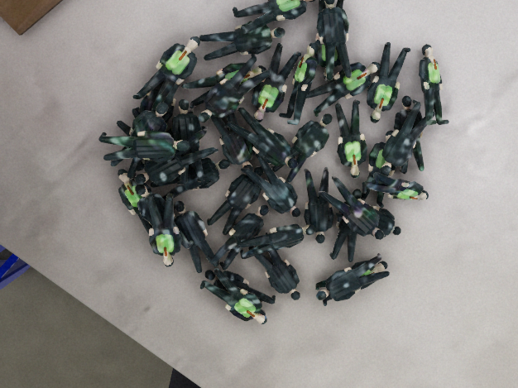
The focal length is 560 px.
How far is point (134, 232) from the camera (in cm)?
24.6
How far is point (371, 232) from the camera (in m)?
0.24
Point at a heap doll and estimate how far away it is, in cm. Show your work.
Position in the image: (184, 64)
Edges: (158, 62), (183, 80)
Size in pixels = √((183 - 158)² + (80 - 62)²) = 31 px
Physical size ≈ 1.2 cm
Depth = focal length × physical size / size in pixels = 560 × 1.2 / 31 = 21.7 cm
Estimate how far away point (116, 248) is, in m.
0.25
